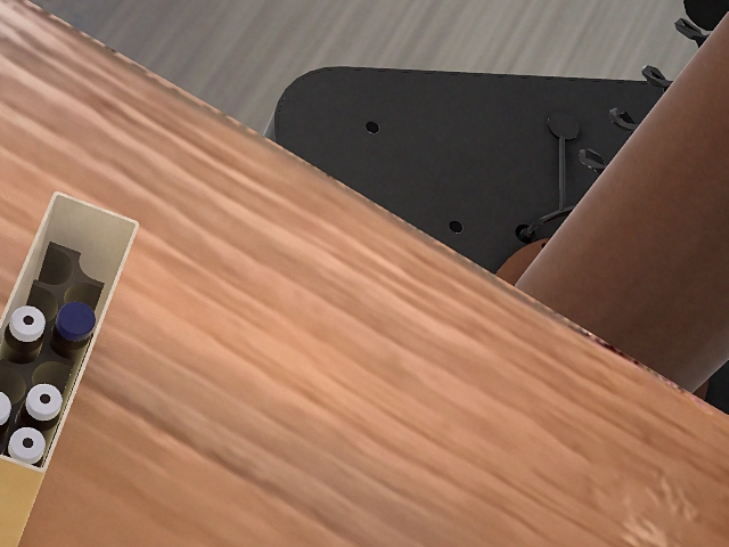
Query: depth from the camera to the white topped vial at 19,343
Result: ~0.55 m.
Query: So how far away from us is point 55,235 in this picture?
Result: ~0.60 m.
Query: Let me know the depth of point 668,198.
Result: ~1.07 m.
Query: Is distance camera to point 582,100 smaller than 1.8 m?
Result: Yep.
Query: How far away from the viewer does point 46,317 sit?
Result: ~0.59 m.
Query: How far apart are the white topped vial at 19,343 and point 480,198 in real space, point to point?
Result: ~0.84 m.
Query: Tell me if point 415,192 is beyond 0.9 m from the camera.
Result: Yep.
